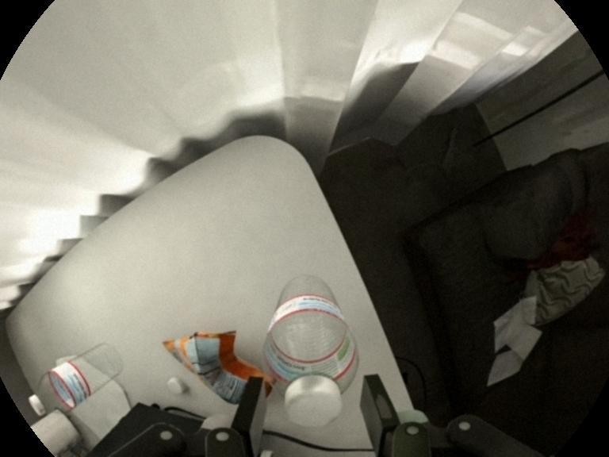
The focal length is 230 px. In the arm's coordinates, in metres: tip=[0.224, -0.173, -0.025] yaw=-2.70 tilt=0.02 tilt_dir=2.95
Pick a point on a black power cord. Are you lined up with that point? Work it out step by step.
Black power cord: at (294, 440)
Spot straight below the gripper: (313, 383)
Gap right in the image: about -0.016 m
Gap up in the image: about -0.208 m
Image right, in the arm's axes = (cos(yaw), sin(yaw)) = (cos(-2.70), sin(-2.70)) = (-0.904, -0.427)
Image up, in the arm's axes = (-sin(yaw), cos(yaw)) = (0.427, -0.904)
Move = gap right * image right + gap up * image up = -0.016 * (-0.904, -0.427) + (-0.208) * (0.427, -0.904) = (-0.074, 0.195) m
New position = tip + move = (0.224, -0.173) + (-0.074, 0.195) = (0.150, 0.022) m
Length of the move = sqrt((-0.074)^2 + 0.195^2) = 0.209 m
Lined up (within 0.02 m)? 0.209 >= 0.02, so no
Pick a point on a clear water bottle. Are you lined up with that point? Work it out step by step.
Clear water bottle: at (103, 358)
Spot straight below the gripper: (313, 383)
Gap right in the image: about -0.323 m
Gap up in the image: about -0.121 m, ignoring height (the point only appears above the landing spot because of the viewpoint)
Image right, in the arm's axes = (cos(yaw), sin(yaw)) = (cos(-2.70), sin(-2.70)) = (-0.904, -0.427)
Image up, in the arm's axes = (-sin(yaw), cos(yaw)) = (0.427, -0.904)
Move = gap right * image right + gap up * image up = -0.323 * (-0.904, -0.427) + (-0.121) * (0.427, -0.904) = (0.240, 0.247) m
New position = tip + move = (0.224, -0.173) + (0.240, 0.247) = (0.464, 0.074) m
Length of the move = sqrt(0.240^2 + 0.247^2) = 0.344 m
Lined up (within 0.02 m)? 0.344 >= 0.02, so no
